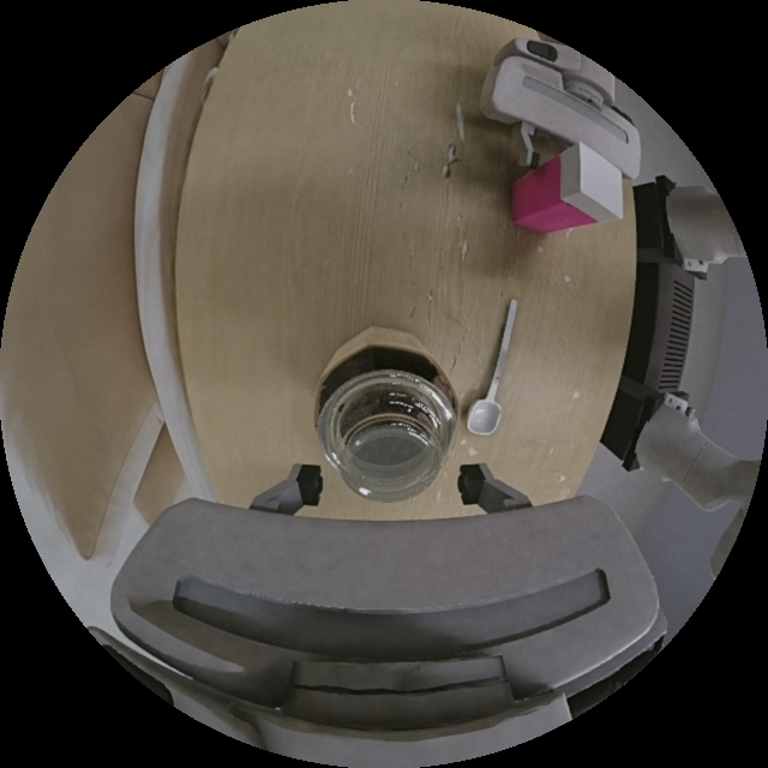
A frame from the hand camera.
the pink container at (x=540, y=201) left/right of gripper = right
end effector to the pink container at (x=540, y=201) axial = 0.118 m
the white spoon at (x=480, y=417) horizontal side vs hand = right
jaw tip to the glass jar lid at (x=393, y=444) distance = 0.017 m
left-right and up-down from the tool axis to the spot at (x=491, y=355) = 0.129 m to the right, then 0.025 m up
